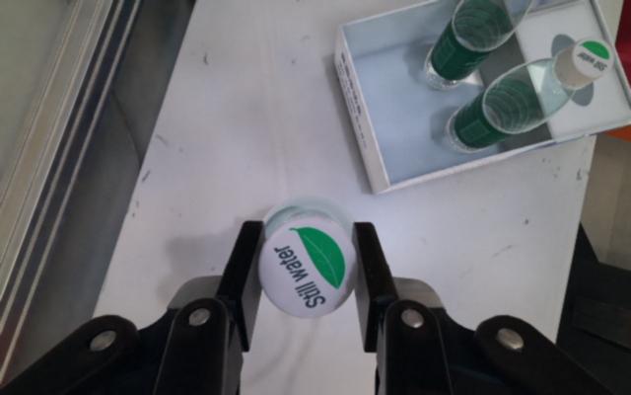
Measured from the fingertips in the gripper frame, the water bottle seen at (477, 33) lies 6 in right, 3 in up and 9 in forward.
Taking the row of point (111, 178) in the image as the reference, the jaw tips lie below it.
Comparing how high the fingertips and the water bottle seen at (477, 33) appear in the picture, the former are lower.
